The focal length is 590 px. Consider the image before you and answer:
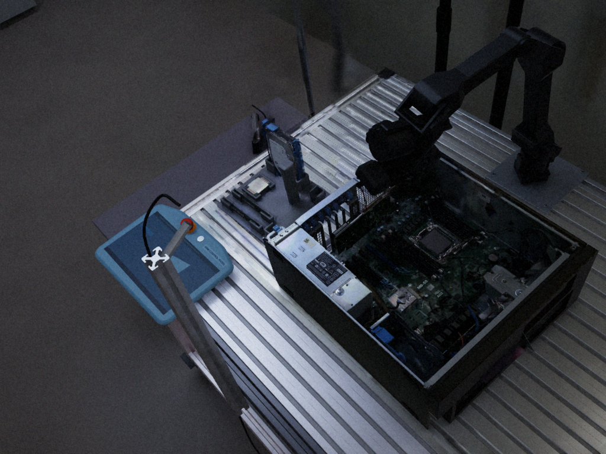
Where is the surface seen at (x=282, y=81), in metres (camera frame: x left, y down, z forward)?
(0.097, -0.693, 2.810)

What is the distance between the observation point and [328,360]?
1188 mm

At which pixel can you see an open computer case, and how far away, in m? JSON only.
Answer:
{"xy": [483, 247], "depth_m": 1.275}

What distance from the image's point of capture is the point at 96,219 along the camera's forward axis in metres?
1.920

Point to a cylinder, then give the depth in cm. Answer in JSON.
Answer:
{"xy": [256, 120], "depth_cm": 206.8}

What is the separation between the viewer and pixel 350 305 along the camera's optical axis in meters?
1.064

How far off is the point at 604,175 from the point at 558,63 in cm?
118.4

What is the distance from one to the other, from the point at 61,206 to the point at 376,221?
5.600ft

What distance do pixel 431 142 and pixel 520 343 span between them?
422mm

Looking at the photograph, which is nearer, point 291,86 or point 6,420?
point 6,420

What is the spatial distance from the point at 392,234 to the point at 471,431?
44.5 cm

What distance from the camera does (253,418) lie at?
167.1cm

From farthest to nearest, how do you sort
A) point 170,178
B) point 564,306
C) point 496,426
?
point 170,178
point 564,306
point 496,426

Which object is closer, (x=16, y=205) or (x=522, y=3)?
(x=522, y=3)

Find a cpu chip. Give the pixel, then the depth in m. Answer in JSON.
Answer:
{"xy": [260, 185], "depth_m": 1.482}

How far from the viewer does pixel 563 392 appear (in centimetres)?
108.7

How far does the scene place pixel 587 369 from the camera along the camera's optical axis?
111.4cm

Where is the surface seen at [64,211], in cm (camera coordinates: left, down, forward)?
(99.8, -6.6, 246.7)

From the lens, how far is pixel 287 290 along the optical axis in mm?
1267

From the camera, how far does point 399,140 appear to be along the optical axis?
1006mm
